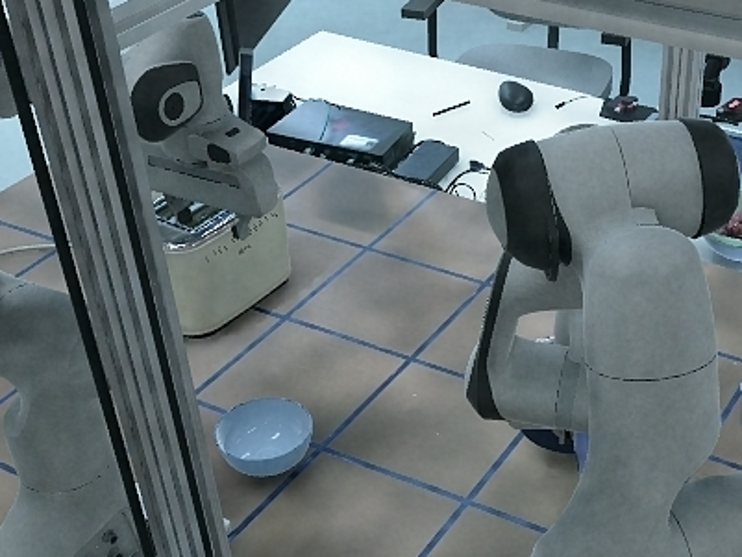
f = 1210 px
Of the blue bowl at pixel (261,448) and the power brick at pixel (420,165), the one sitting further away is the power brick.
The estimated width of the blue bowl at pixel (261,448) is 0.14 m.
